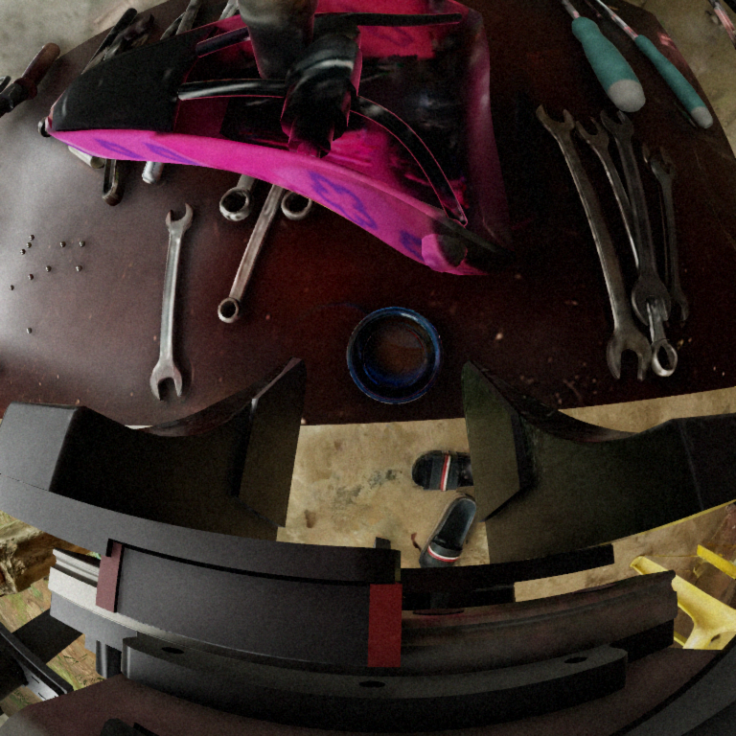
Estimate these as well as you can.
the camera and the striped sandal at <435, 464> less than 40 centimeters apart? No
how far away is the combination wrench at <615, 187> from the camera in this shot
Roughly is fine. 16 centimeters
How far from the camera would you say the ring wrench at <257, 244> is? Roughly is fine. 17 centimeters
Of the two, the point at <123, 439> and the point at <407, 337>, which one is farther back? The point at <407, 337>
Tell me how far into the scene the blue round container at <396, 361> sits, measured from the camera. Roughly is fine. 17 centimeters
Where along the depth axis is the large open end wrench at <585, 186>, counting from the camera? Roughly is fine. 16 centimeters
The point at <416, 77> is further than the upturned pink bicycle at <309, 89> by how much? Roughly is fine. 6 centimeters
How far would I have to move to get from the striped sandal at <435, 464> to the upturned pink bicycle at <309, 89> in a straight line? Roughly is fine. 87 centimeters
